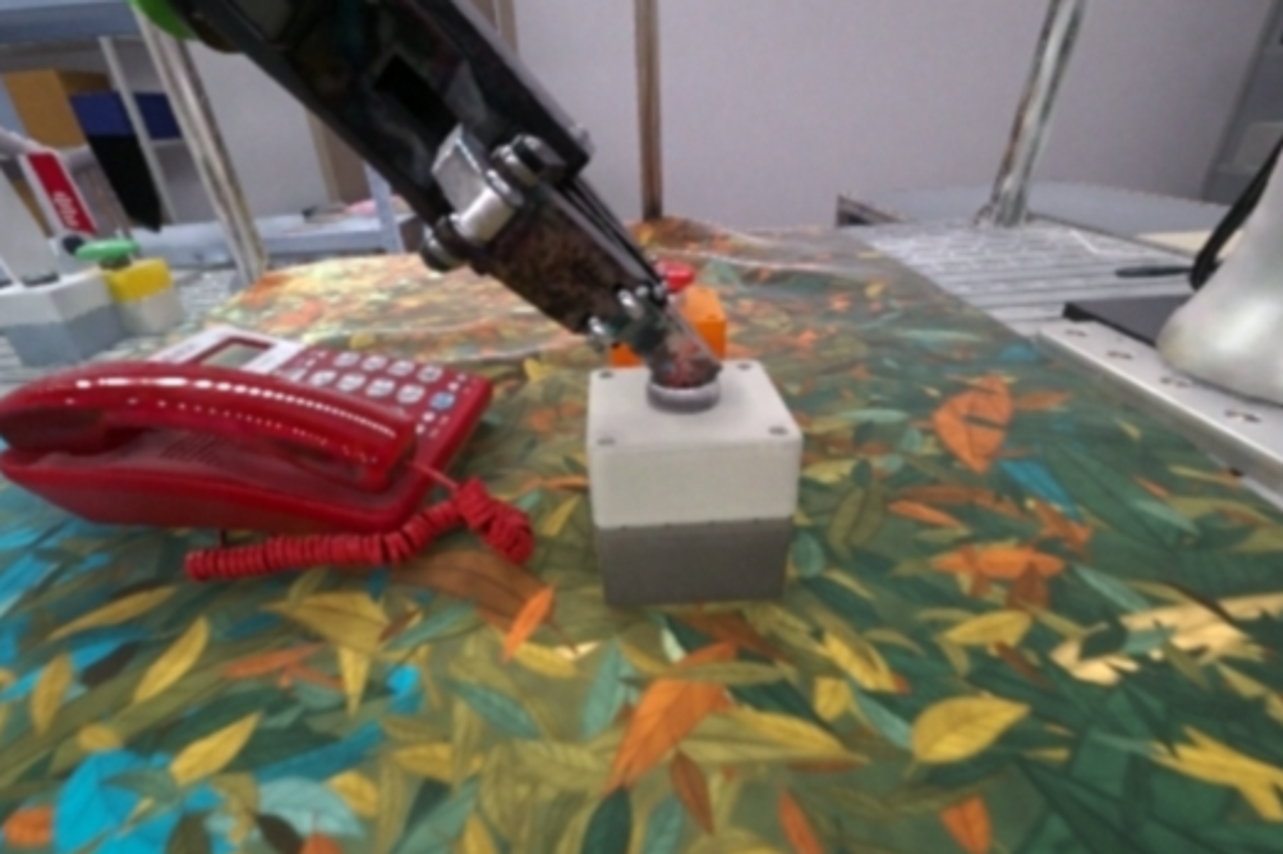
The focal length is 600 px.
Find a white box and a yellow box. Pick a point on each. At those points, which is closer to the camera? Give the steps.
White box: pixel (727, 504), depth ≈ 22.0 cm
Yellow box: pixel (141, 312), depth ≈ 65.0 cm
Depths: 22.0 < 65.0
Closer: white box
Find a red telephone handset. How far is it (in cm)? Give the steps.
Position in the image: (121, 396)
Opposite edges: (2, 395), (416, 445)
Span in the image = √((416 − 2)² + (445 − 395)²) = 417 px
Actual span ≈ 19.3 cm
Depth = focal length × actual span ÷ span in the image = 600 × 19.3 ÷ 417 = 27.8 cm
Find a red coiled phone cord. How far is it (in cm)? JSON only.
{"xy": [302, 553], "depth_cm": 27.5}
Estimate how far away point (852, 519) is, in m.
0.29
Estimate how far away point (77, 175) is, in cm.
88.9
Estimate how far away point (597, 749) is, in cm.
19.4
